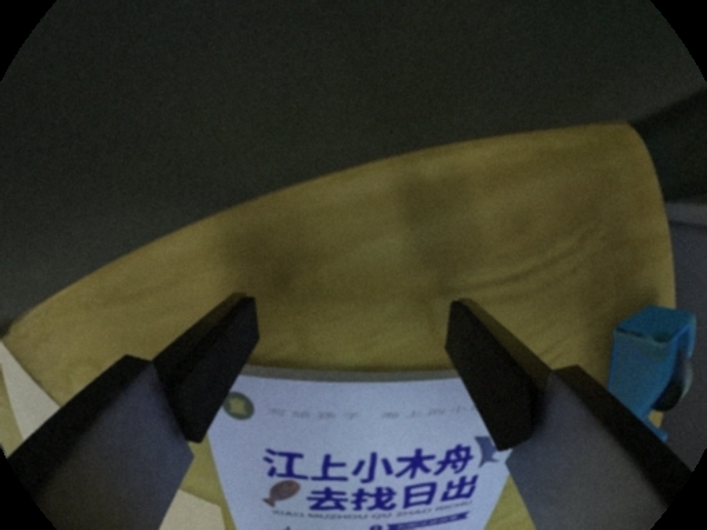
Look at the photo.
Say the depth of pixel (242, 438). Give it in cm. Leave out the unit. 9.2
I want to know how far pixel (409, 421) is from the camera. Give it in cm. Leave out the unit. 9.4
How far apart are pixel (246, 369) and pixel (412, 410) in real space, point to point (cm)? Leave out the unit. 6.7
Is pixel (246, 369) at less than 5 centimetres from the camera? No
What is the true 3D distance from pixel (409, 421) to pixel (292, 417) (cm)? Leave out the unit. 4.6
Checking: how far is pixel (412, 410) from my camera right now (cm)? Leave out the unit. 9.4
how far is it pixel (242, 438) to pixel (281, 468)
Give it in cm. Leave out the unit. 2.2
Find the depth of pixel (281, 468). Give it in cm. Leave out the unit. 9.2
